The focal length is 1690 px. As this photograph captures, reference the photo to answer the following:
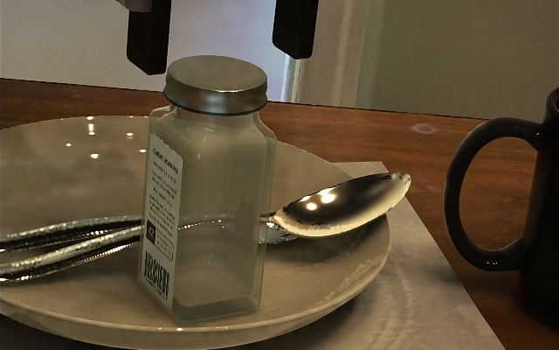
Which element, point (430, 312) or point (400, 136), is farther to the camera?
point (400, 136)

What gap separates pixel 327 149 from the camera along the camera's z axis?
0.93 meters

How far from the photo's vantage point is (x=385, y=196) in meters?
0.80

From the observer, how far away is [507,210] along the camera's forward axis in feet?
2.89

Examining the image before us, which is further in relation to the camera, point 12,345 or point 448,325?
point 448,325

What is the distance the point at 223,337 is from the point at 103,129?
210 millimetres

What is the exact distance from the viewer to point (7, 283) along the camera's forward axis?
740mm

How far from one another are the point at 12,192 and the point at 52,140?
0.04 m

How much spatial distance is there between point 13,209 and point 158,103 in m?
0.18

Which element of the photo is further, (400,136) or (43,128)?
(400,136)

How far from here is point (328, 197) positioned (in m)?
0.81

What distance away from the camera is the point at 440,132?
0.97 metres

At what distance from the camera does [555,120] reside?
0.74 meters

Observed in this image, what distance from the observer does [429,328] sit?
0.75m

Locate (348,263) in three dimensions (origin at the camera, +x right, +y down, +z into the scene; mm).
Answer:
(32, 41, 776)

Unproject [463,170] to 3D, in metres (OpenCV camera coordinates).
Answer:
(0.083, -0.002, 0.765)

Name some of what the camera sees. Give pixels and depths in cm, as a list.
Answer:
- square glass spice jar (212,236): 70.8 cm
- silver spoon (355,206): 80.2 cm
- black mug (529,262): 77.3 cm
- fork (35,241): 76.9 cm

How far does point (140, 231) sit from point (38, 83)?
250 millimetres
